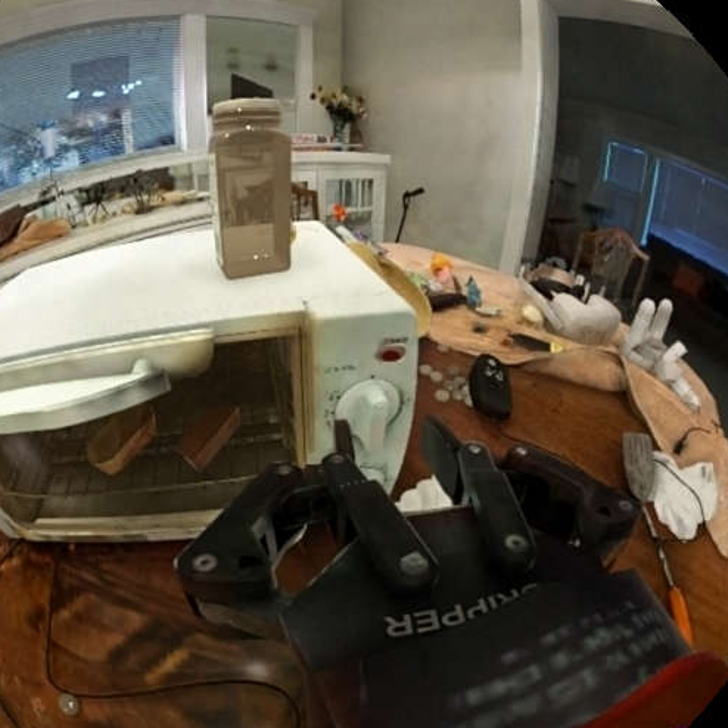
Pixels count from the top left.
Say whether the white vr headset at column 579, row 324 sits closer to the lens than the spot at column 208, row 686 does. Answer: No.
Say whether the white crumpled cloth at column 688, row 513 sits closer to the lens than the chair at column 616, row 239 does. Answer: Yes.
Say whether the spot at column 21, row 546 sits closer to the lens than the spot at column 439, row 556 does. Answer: No.
